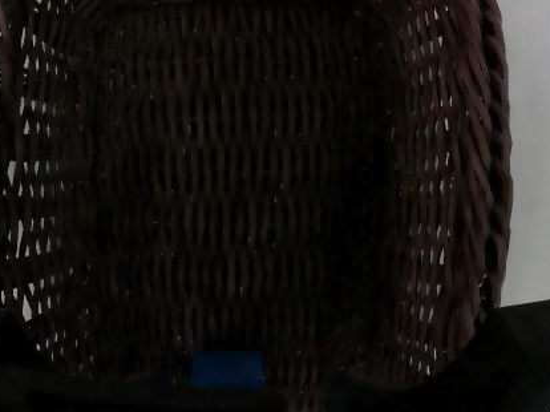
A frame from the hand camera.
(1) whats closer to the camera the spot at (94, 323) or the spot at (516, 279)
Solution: The spot at (94, 323)
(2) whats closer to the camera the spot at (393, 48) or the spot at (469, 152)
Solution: The spot at (469, 152)
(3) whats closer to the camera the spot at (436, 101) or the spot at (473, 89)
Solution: The spot at (473, 89)
